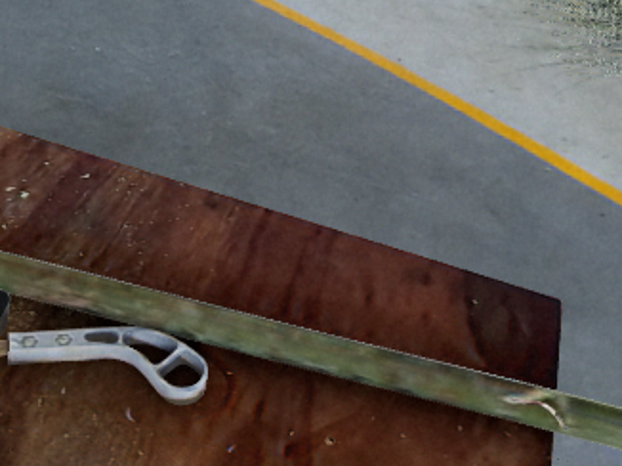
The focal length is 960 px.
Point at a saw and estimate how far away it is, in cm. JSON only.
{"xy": [20, 354], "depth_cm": 60.4}
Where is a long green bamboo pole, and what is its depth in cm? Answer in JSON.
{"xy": [205, 329], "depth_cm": 62.8}
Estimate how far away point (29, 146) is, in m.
0.79
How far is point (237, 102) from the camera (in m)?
2.15
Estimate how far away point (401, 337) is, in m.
0.68
